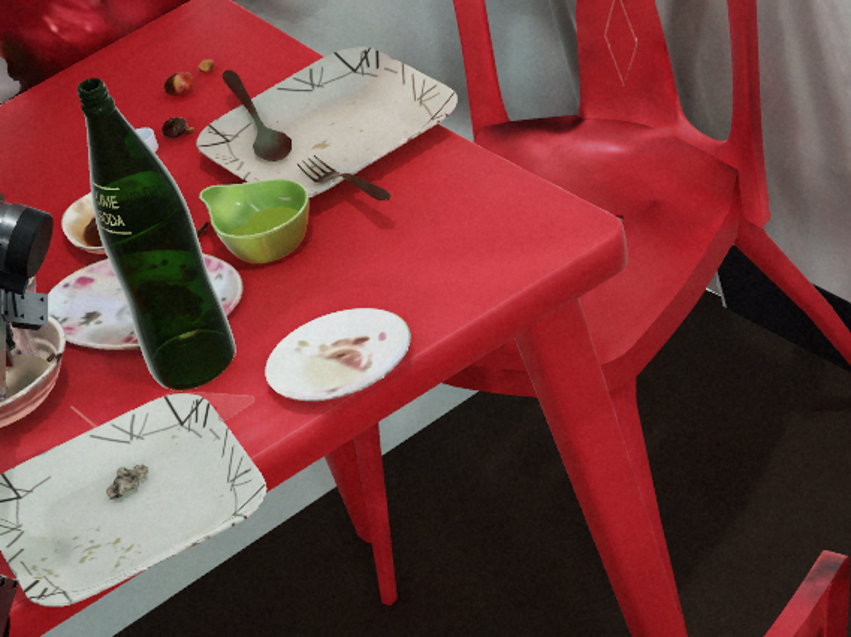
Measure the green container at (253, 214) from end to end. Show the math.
Real size ≈ 8.8 cm
Edges: (212, 227), (307, 216)
Apparent size = √((307 - 212)² + (227 - 216)²) = 96 px
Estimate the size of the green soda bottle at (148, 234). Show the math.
Real size ≈ 28.6 cm
Edges: (93, 77), (201, 385)
Apparent size = √((201 - 93)² + (385 - 77)²) = 326 px
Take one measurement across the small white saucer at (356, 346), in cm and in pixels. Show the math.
Real size ≈ 12.7 cm
Edges: (266, 378), (409, 330)
Apparent size = √((409 - 266)² + (378 - 330)²) = 151 px
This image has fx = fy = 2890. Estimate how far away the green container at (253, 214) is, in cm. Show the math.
Depth = focal length · real size / apparent size = 2890 · 8.8 / 96 = 264.9 cm
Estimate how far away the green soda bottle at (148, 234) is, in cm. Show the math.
Depth = focal length · real size / apparent size = 2890 · 28.6 / 326 = 253.5 cm
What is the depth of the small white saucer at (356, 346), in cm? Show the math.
Depth = focal length · real size / apparent size = 2890 · 12.7 / 151 = 243.1 cm
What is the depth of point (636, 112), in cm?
317.5
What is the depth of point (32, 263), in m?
2.105
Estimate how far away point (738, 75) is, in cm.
300.6
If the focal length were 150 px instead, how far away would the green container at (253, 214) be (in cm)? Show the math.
Depth = focal length · real size / apparent size = 150 · 8.8 / 96 = 13.8 cm
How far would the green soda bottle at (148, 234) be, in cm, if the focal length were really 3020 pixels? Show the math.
Depth = focal length · real size / apparent size = 3020 · 28.6 / 326 = 264.9 cm
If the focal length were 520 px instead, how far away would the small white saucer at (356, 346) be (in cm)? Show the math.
Depth = focal length · real size / apparent size = 520 · 12.7 / 151 = 43.7 cm
